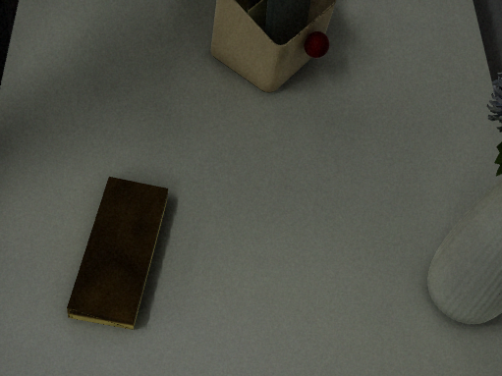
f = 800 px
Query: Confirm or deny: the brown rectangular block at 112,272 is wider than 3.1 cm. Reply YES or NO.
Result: YES
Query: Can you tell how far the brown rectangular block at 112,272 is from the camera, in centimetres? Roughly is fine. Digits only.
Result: 78
